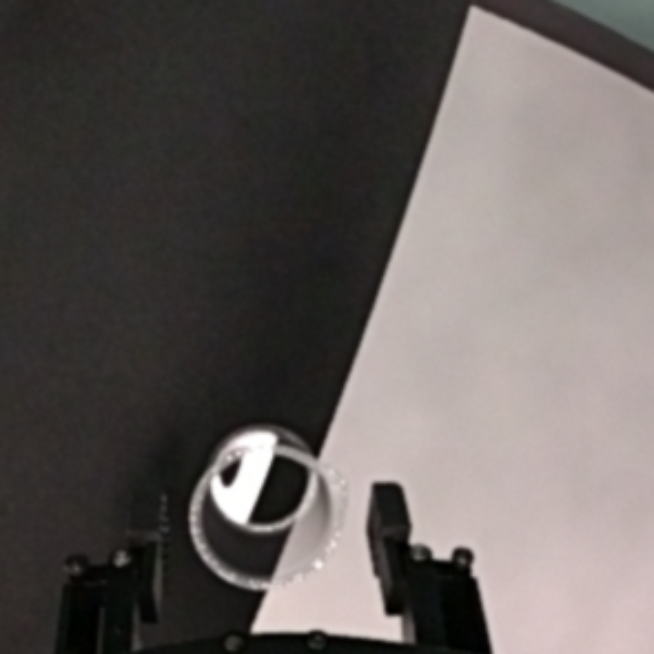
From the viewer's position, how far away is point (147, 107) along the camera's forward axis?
21.6cm

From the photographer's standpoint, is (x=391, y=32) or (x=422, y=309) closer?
(x=391, y=32)

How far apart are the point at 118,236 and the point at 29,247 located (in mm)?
30

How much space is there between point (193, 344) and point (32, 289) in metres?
0.06

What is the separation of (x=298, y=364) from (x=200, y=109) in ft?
0.29

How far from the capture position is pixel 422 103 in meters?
0.23

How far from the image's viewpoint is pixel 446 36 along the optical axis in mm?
227

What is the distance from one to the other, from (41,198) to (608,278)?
0.97m

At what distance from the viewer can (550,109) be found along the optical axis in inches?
40.11

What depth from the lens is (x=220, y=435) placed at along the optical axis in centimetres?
21.8

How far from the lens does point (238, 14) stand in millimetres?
219

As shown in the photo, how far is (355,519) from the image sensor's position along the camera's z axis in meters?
0.98

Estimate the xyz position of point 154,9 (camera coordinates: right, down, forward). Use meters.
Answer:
(-0.056, -0.108, 0.216)

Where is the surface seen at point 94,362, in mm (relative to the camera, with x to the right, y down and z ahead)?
(-74, 11, 213)

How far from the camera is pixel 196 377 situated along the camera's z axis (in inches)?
8.54
